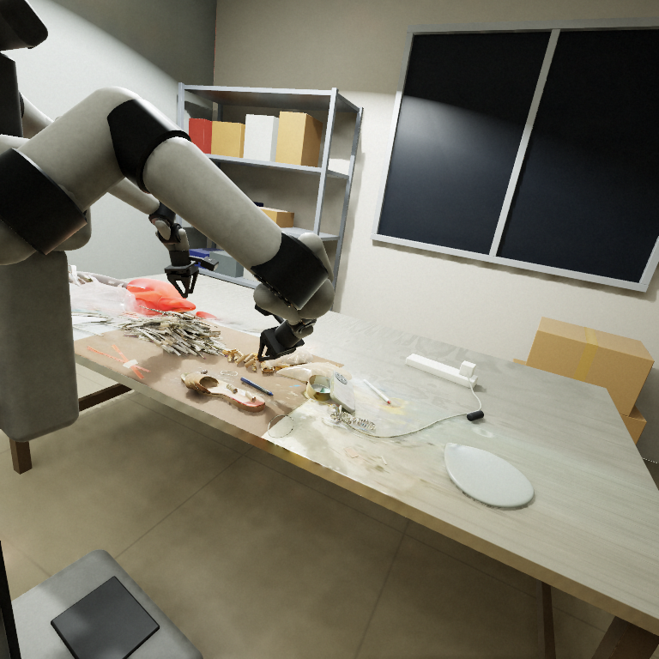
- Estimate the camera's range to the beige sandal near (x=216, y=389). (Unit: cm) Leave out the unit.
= 94.8
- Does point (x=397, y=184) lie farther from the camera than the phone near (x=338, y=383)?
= Yes.
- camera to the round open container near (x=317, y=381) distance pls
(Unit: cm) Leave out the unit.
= 106.5
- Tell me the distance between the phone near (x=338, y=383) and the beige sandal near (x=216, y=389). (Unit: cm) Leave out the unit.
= 31.3
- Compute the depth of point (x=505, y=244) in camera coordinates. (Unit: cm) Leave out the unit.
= 238.7
